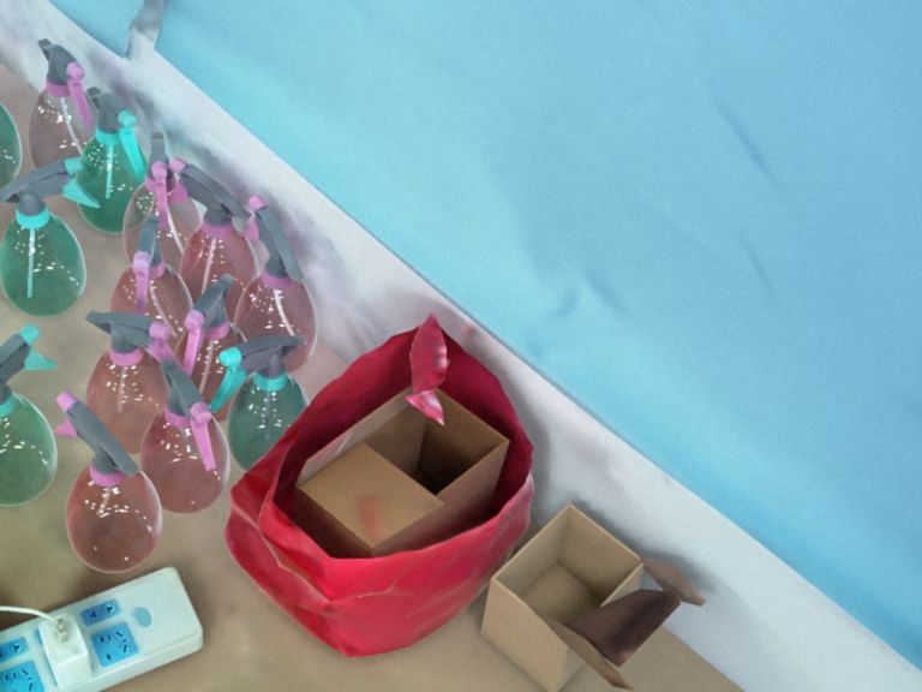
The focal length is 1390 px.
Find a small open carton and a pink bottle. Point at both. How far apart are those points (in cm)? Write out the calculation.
Small open carton: at (575, 571), depth ≈ 134.1 cm
Pink bottle: at (131, 505), depth ≈ 123.3 cm
Offset across the image ≈ 41.0 cm
Depth offset = 134.1 - 123.3 = 10.8 cm
Straight-line distance = √(offset across the image² + depth offset²) = √(41.0² + 10.8²) = 42.4 cm
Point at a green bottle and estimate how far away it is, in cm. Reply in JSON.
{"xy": [57, 276], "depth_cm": 141.1}
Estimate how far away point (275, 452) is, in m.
1.182
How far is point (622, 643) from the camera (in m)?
1.169
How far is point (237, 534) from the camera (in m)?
1.255
